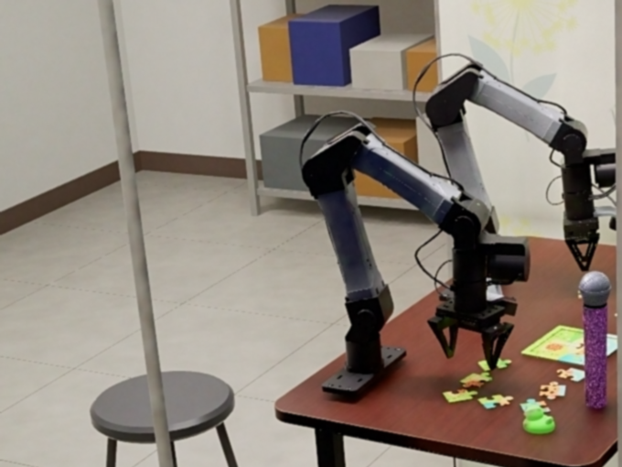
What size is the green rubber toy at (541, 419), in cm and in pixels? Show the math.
Real span ≈ 4.6 cm
Endpoints: (525, 419), (553, 419)
Span in pixels = 553 - 525 = 28 px
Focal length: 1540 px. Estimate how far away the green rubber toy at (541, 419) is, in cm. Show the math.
Distance = focal length × real span / span in pixels = 1540 × 4.6 / 28 = 253.0 cm
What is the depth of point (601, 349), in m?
2.492
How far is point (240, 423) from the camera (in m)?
4.379
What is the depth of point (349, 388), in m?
2.619
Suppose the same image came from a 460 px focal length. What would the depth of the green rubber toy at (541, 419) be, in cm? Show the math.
Distance = focal length × real span / span in pixels = 460 × 4.6 / 28 = 75.6 cm
